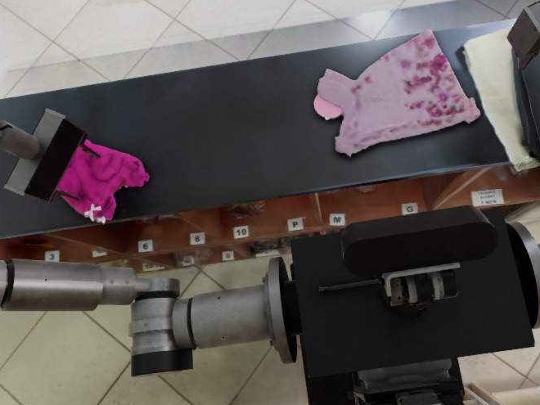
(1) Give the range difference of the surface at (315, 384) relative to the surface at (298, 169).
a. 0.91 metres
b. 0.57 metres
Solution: b
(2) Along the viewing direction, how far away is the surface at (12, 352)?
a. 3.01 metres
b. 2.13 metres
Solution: b
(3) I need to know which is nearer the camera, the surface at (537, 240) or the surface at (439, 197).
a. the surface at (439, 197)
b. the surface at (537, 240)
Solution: a
